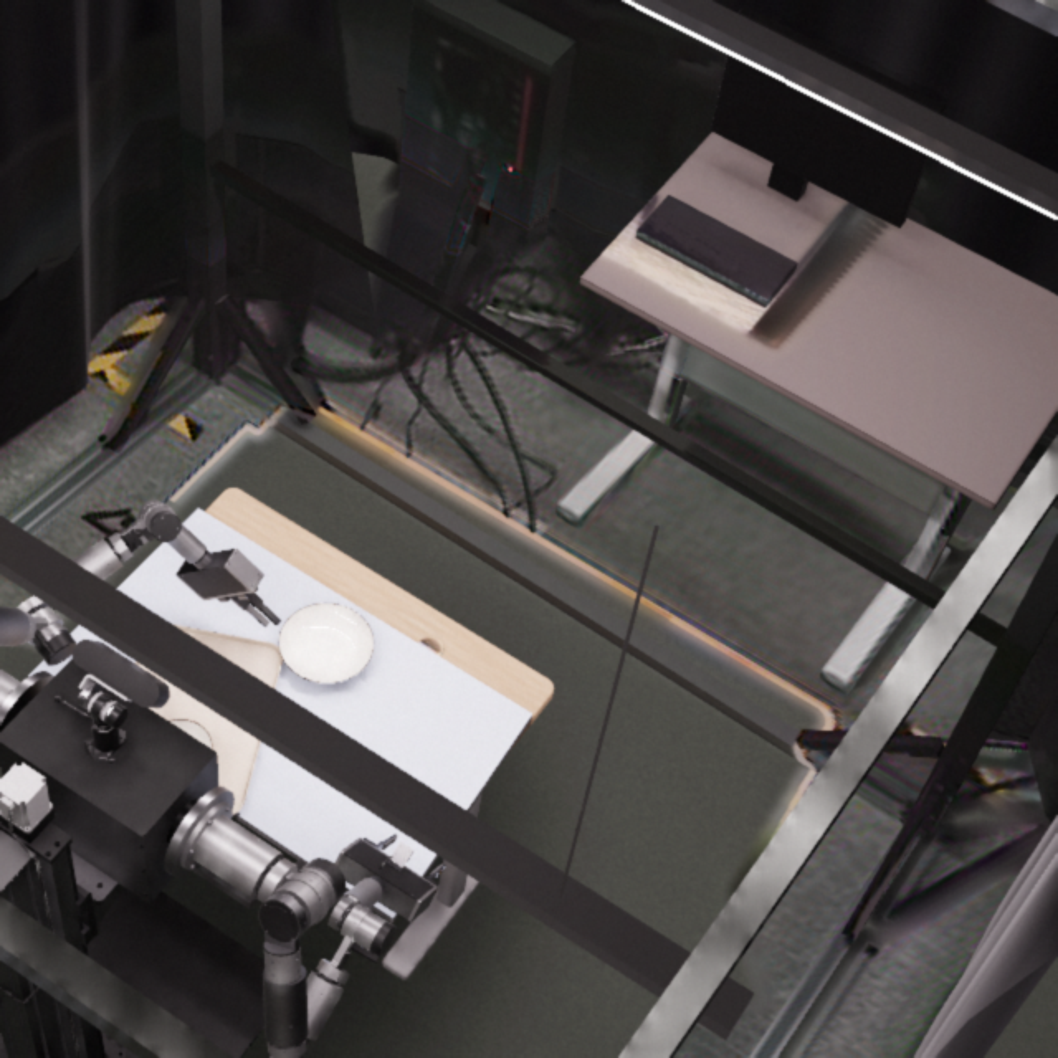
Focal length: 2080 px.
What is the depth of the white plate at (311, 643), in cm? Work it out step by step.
Real span ≈ 17.9 cm
Edges: (277, 643), (373, 643)
Span in pixels = 373 - 277 = 96 px
Depth = focal length · real span / span in pixels = 2080 · 17.9 / 96 = 387.8 cm
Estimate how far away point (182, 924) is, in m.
3.96
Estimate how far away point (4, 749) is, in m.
3.19
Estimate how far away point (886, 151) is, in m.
4.41
